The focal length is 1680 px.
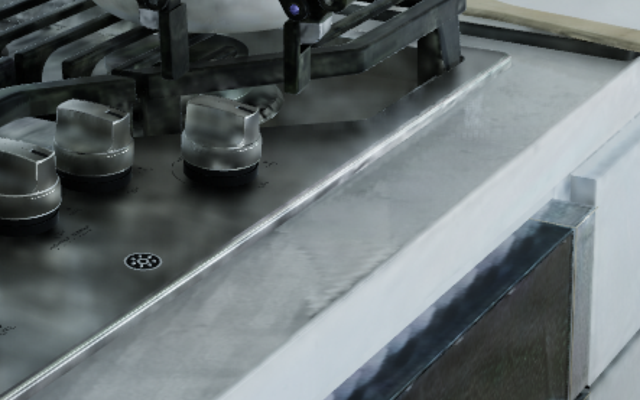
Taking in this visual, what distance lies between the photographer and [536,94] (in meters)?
1.03

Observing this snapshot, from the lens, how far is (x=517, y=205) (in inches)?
37.36

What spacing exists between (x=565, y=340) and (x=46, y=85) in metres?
0.38

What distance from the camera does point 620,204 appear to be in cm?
116.5

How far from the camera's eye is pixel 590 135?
103.4 cm

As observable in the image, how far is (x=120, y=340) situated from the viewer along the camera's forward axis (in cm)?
74.4

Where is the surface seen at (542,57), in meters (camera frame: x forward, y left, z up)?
(1.102, -0.146, 0.094)

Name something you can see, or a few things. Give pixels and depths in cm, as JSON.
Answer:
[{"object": "stove knob", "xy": [236, 142], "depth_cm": 87.3}, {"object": "wooden spatula", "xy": [522, 16], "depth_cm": 113.1}, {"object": "hob grate", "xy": [16, 106], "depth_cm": 91.6}]

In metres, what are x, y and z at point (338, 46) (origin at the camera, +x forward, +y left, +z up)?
(0.979, -0.011, 0.089)

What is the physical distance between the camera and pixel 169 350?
28.92 inches

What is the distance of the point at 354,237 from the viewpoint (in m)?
0.84

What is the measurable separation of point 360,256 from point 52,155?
0.16 m

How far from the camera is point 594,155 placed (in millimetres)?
1156

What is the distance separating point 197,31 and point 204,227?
19.5cm
